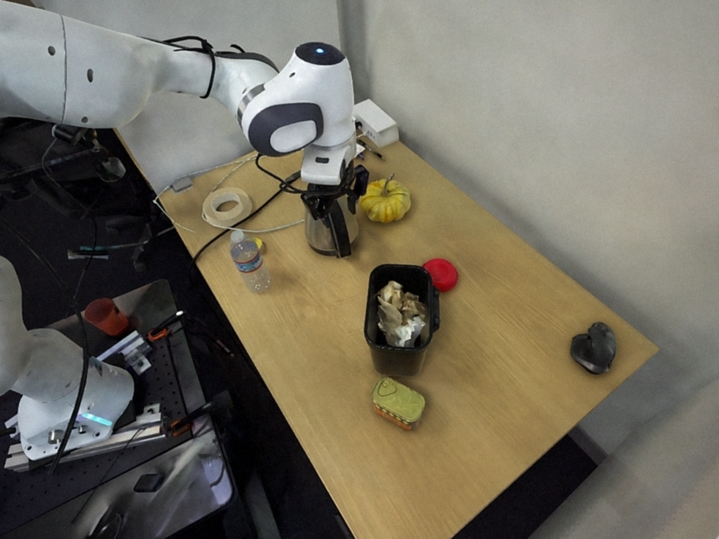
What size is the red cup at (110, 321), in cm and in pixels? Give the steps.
Real size ~ 10.1 cm
Edges: (91, 302), (122, 332)
Size in the image = sqrt((122 - 91)**2 + (332 - 302)**2) = 43 px
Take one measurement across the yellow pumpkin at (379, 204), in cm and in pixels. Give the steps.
Real size ~ 12.9 cm
Edges: (367, 215), (402, 186)
Size in the image = sqrt((402 - 367)**2 + (215 - 186)**2) = 45 px
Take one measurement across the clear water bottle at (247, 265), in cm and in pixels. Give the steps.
Real size ~ 6.2 cm
Edges: (238, 270), (262, 258)
Size in the image = sqrt((262 - 238)**2 + (270 - 258)**2) = 27 px
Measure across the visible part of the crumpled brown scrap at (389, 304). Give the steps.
Real size ~ 11.1 cm
Edges: (384, 334), (394, 281)
Size in the image = sqrt((394 - 384)**2 + (334 - 281)**2) = 54 px
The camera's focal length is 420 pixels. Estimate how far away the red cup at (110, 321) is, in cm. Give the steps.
Distance from the camera = focal length * real size / size in the image = 420 * 10.1 / 43 = 98.7 cm
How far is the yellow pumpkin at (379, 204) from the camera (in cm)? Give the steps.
Distance from the camera = focal length * real size / size in the image = 420 * 12.9 / 45 = 120.4 cm
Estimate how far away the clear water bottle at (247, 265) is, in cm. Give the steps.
Distance from the camera = focal length * real size / size in the image = 420 * 6.2 / 27 = 96.4 cm
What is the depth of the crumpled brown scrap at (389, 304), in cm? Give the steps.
Distance from the camera = focal length * real size / size in the image = 420 * 11.1 / 54 = 86.3 cm
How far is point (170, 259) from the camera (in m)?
2.18
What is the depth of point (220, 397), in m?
1.74
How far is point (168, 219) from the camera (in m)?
2.18
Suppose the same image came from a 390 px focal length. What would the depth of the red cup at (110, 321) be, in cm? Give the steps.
Distance from the camera = focal length * real size / size in the image = 390 * 10.1 / 43 = 91.6 cm
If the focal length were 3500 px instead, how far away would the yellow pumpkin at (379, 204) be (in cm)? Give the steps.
Distance from the camera = focal length * real size / size in the image = 3500 * 12.9 / 45 = 1003.3 cm
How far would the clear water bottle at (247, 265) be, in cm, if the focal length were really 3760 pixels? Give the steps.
Distance from the camera = focal length * real size / size in the image = 3760 * 6.2 / 27 = 863.4 cm
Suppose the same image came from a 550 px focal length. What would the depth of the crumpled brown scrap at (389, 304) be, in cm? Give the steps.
Distance from the camera = focal length * real size / size in the image = 550 * 11.1 / 54 = 113.1 cm
